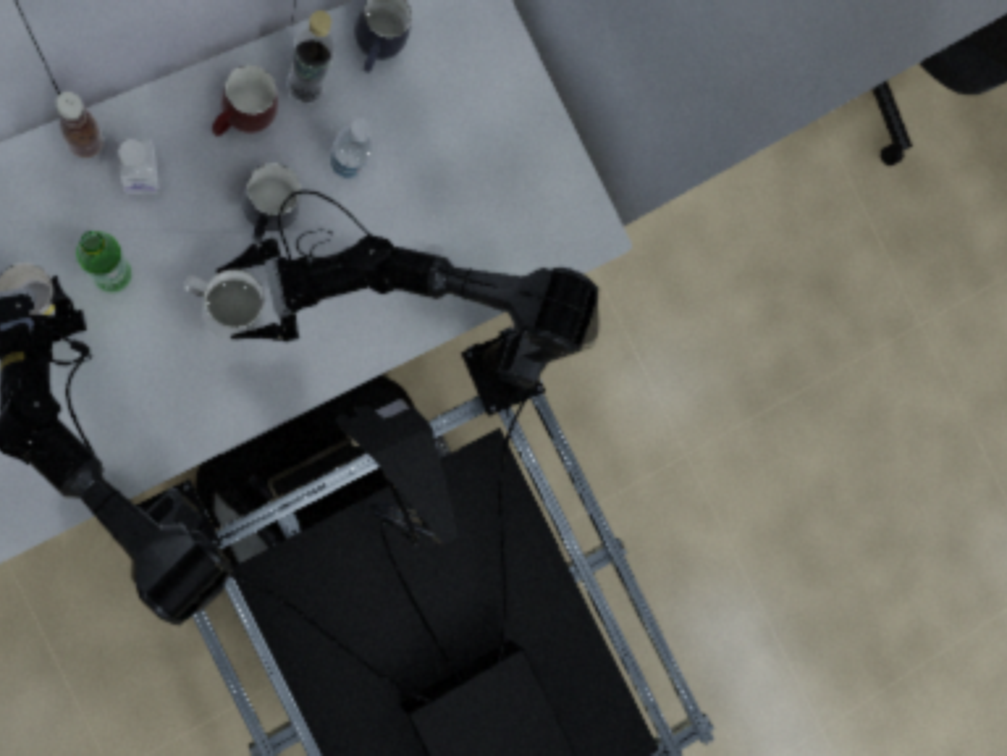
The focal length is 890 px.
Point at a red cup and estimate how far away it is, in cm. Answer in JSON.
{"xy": [255, 90], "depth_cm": 147.5}
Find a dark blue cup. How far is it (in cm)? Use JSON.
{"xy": [386, 19], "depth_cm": 148.3}
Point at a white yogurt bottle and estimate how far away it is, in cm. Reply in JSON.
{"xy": [132, 164], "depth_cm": 131.6}
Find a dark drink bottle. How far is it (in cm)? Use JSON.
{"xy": [308, 59], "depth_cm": 131.6}
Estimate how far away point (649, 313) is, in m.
2.347
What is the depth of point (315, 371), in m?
1.460
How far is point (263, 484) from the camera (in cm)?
192.2
